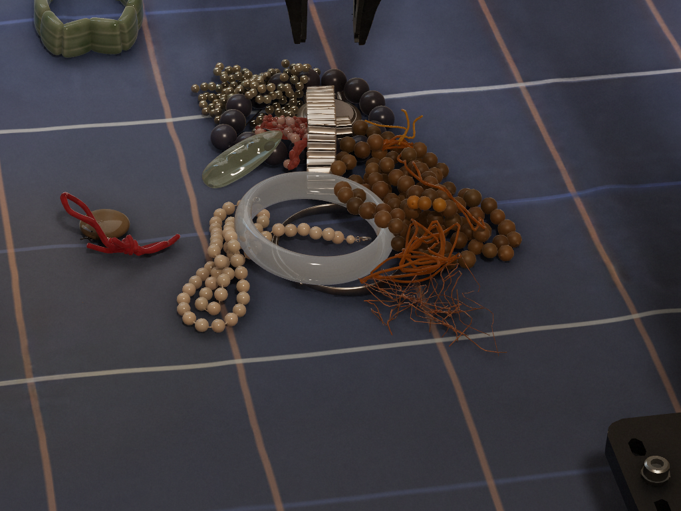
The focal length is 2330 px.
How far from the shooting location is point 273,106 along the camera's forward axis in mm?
1182

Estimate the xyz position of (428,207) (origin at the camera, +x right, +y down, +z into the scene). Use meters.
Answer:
(0.041, -0.022, 1.084)

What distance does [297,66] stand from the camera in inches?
46.78

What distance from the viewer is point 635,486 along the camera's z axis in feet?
3.01

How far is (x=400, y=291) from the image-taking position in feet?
3.52

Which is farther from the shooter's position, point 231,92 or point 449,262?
point 231,92

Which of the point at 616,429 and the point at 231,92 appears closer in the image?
the point at 616,429

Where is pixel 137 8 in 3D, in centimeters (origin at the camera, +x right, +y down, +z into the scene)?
(-10.7, -13.0, 123.0)

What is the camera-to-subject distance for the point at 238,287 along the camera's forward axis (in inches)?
42.01

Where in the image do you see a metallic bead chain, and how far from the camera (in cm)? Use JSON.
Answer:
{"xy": [224, 88], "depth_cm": 119.9}

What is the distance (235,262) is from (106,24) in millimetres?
201

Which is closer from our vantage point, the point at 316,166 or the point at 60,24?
the point at 316,166

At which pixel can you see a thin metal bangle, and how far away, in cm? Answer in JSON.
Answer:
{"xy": [341, 209], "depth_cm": 112.4}

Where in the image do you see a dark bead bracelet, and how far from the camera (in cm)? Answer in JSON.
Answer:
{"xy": [358, 90], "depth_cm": 118.9}

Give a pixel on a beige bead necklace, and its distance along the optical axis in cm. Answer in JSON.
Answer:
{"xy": [217, 270], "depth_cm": 107.4}

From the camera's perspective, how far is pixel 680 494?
915mm

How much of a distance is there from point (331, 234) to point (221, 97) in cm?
12.6

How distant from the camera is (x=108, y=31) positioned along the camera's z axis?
1215 millimetres

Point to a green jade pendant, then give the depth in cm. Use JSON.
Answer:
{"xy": [249, 152], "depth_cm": 113.9}

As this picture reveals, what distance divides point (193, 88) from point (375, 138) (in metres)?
0.11

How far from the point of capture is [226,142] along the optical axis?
1154mm

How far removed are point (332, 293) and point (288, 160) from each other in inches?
3.81

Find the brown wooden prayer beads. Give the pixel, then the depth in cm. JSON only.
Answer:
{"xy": [414, 197], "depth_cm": 108.7}
